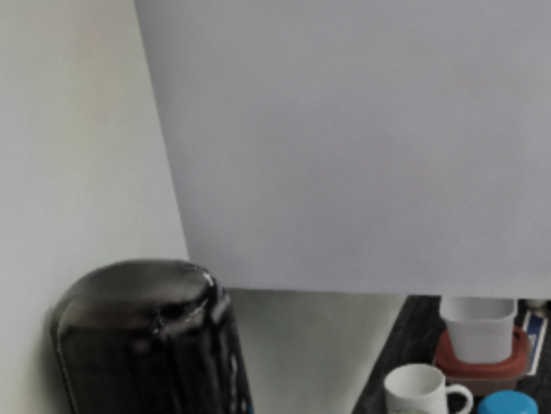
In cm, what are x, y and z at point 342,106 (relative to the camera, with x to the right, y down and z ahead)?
(4.9, -7.3, 75.5)

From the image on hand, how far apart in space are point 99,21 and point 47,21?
0.064 m

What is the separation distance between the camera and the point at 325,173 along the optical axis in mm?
783

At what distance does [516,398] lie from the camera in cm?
135.6

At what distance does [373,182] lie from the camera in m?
0.772

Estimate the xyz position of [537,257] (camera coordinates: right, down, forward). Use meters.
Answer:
(0.191, 0.037, 0.752)

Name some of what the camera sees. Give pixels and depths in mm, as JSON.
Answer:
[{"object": "white mug", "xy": [418, 392], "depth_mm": 1392}]

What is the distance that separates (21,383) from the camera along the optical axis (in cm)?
64.6

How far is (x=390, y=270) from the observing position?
0.800 metres

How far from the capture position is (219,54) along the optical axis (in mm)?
771

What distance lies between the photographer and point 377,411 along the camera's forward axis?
132.6 cm

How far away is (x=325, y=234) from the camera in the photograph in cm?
80.6
